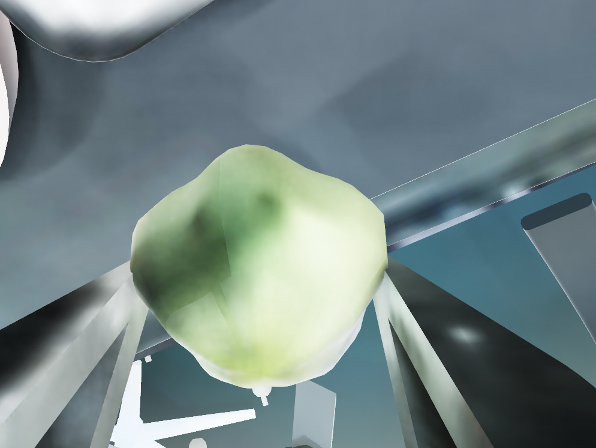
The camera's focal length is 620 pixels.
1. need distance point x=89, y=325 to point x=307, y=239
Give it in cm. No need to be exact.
4 centimetres or so.
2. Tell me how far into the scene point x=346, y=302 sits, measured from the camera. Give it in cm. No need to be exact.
It's roughly 12 centimetres from the lens.
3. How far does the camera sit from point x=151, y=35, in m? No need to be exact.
That's 0.14 metres.
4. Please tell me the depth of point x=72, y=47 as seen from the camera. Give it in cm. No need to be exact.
That's 14 centimetres.
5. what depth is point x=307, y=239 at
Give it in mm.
Around 118 millimetres.
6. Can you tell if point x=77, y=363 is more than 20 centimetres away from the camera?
No
